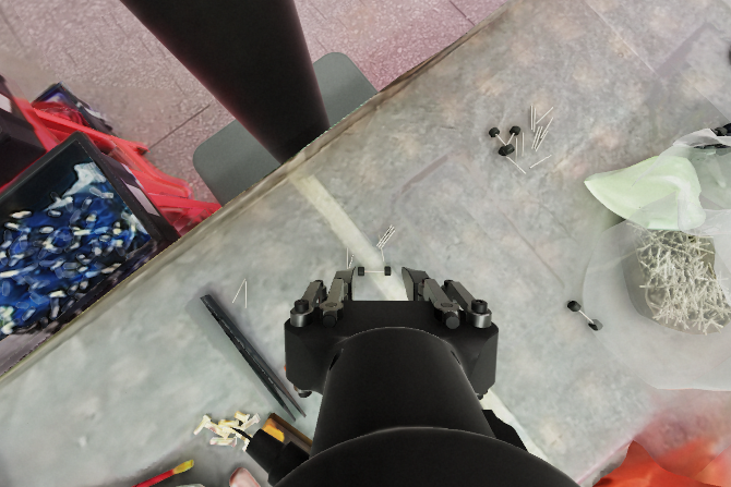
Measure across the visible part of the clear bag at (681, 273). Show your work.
Physical size ≈ 18.7 cm
Endpoints: (681, 137), (681, 388)
Size in pixels = 388 - 137 = 251 px
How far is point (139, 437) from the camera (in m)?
0.233
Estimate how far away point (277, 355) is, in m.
0.239
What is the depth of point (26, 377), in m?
0.242
